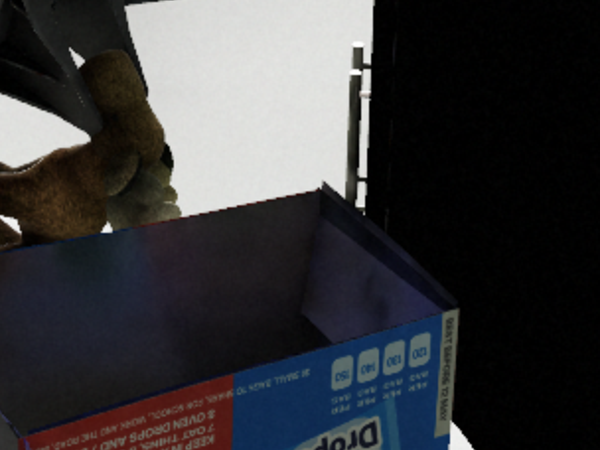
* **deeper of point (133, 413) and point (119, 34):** point (119, 34)
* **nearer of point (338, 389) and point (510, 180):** point (338, 389)
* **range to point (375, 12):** 2.61 m
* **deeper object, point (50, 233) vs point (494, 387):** point (494, 387)
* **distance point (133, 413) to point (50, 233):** 0.48 m
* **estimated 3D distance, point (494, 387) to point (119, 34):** 0.82 m
